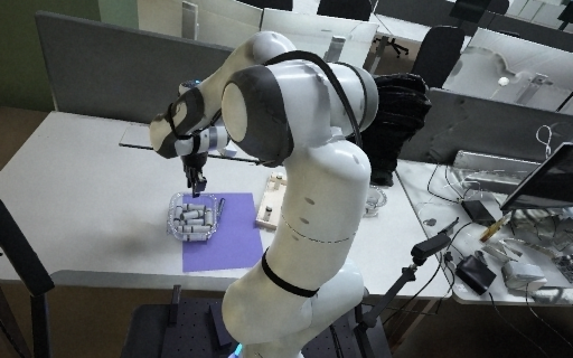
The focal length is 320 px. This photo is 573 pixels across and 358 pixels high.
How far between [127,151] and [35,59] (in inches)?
59.56

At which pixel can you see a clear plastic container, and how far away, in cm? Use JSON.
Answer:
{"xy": [188, 215], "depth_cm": 104.2}

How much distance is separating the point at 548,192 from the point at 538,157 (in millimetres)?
494

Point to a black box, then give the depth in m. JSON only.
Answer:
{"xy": [472, 207], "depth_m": 1.493}

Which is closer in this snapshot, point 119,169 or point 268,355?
point 268,355

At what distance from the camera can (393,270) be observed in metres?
1.16

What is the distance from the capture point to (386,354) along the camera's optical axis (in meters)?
0.90

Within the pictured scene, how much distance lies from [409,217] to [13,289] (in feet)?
5.99

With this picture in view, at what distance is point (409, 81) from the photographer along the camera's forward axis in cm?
129.9

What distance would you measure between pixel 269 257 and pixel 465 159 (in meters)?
1.60

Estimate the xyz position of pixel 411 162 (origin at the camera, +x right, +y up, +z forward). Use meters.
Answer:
(0.662, 0.086, 1.706)

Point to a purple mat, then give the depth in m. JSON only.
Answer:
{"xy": [245, 244], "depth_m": 1.089}

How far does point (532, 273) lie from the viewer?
1.19 meters

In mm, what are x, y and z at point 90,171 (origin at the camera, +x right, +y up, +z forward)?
(-714, 26, 1168)

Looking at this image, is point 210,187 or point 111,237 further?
point 210,187

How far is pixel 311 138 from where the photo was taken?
37.8 centimetres

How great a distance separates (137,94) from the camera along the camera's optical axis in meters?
1.34

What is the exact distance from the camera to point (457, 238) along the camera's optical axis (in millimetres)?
1353

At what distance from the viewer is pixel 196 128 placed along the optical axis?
0.59 meters

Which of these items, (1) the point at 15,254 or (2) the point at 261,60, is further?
(1) the point at 15,254
